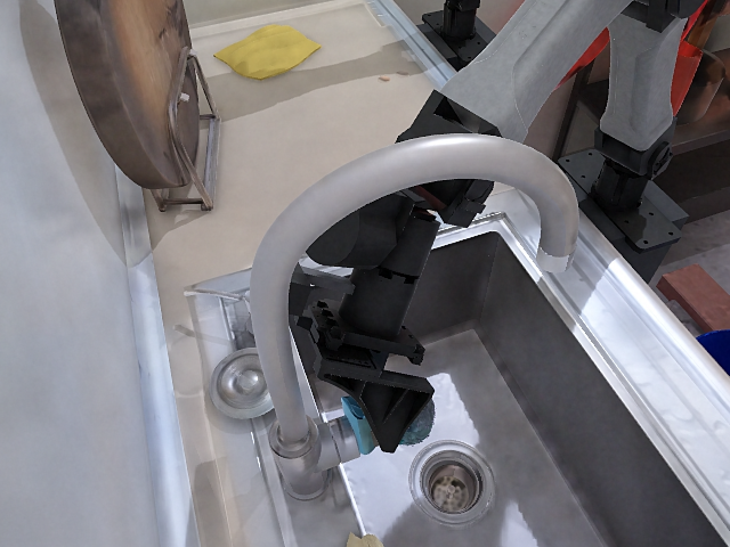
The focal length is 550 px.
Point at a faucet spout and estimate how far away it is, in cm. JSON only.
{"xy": [269, 333], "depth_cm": 33.1}
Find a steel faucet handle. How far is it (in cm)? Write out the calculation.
Pixel: (346, 437)
Edge pixels: (337, 417), (351, 460)
Span in the image = sqrt((351 - 337)^2 + (460 - 417)^2) = 45 px
Actual span ≈ 4.0 cm
Distance from the camera = focal length * actual span / span in the image = 550 * 4.0 / 45 = 48.9 cm
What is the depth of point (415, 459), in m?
0.779
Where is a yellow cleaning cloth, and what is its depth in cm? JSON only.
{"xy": [266, 57], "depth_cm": 101.4}
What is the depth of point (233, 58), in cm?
102.5
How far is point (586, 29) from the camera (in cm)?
41.5
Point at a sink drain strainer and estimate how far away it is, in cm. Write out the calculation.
Pixel: (452, 481)
Edge pixels: (433, 471), (468, 506)
Span in the image = sqrt((468 - 433)^2 + (506 - 471)^2) = 49 px
Actual span ≈ 7.0 cm
Distance from the camera = focal length * actual span / span in the image = 550 * 7.0 / 49 = 78.6 cm
